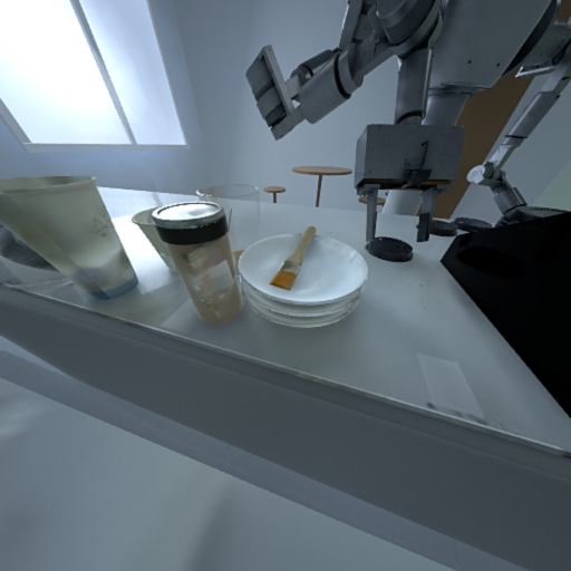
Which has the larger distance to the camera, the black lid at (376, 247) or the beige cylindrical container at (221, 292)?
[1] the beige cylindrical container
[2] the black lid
2

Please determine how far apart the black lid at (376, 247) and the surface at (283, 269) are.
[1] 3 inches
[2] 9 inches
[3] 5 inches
2

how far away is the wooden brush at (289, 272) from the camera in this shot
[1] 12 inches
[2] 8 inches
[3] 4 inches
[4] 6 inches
2

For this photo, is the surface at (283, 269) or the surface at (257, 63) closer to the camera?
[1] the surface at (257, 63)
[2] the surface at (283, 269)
2

